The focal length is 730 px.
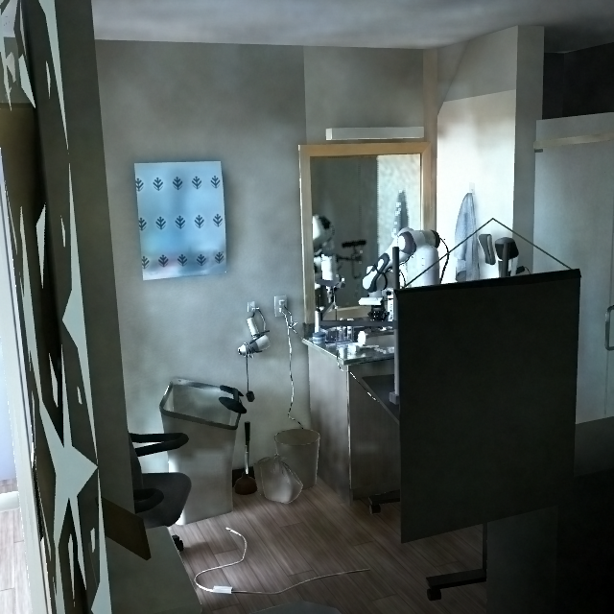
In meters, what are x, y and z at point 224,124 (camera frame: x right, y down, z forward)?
(-0.435, -0.957, 3.844)

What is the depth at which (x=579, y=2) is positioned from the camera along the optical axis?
3.088 metres

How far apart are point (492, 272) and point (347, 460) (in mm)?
1263

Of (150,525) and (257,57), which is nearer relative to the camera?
(150,525)

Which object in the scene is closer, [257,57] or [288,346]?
[257,57]

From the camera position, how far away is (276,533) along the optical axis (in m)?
3.637

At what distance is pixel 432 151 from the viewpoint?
4332mm

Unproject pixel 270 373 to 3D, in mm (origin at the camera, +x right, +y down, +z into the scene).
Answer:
(-210, 379, 4172)

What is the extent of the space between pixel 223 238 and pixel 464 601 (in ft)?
6.955

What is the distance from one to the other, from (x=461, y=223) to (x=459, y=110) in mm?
634

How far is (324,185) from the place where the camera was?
4.114 meters

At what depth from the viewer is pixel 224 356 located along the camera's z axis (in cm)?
405.4

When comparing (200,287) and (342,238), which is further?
(342,238)

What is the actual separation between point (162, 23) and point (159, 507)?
209.0 centimetres

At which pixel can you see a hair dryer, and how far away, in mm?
[262,343], 4044 mm

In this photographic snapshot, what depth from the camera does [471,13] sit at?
324.9cm

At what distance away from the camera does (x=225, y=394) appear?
13.179ft

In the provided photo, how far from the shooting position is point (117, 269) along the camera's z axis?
3.759m

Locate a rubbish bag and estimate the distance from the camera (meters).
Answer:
(276, 478), 3.931 meters
